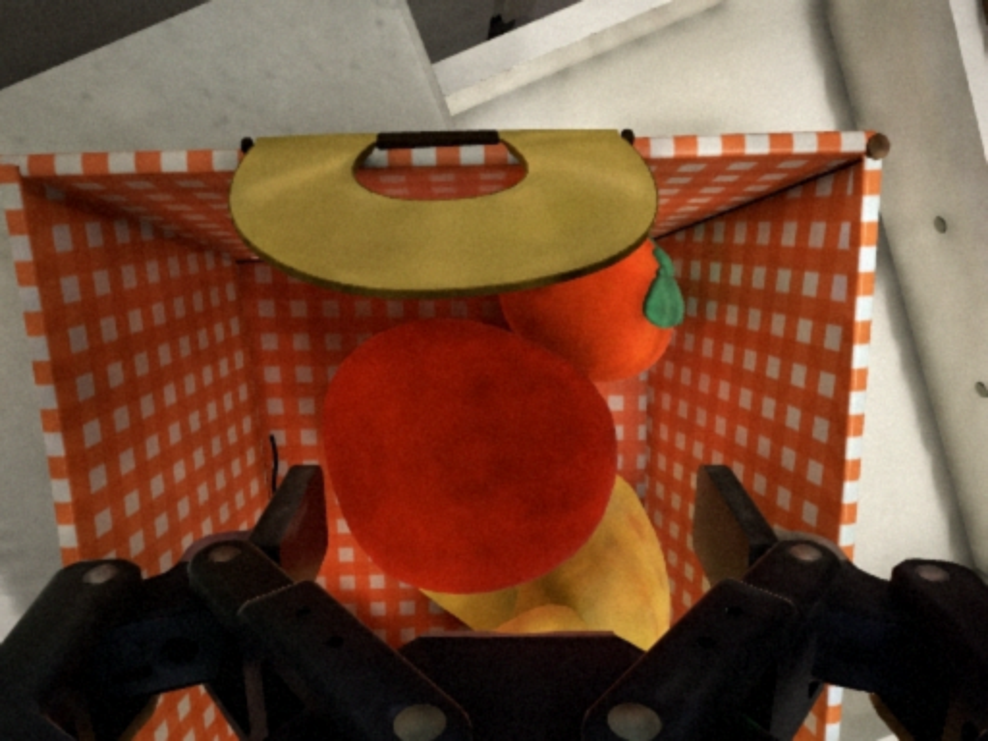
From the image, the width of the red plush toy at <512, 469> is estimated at 75 millimetres.
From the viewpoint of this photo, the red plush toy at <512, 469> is 177 millimetres away.
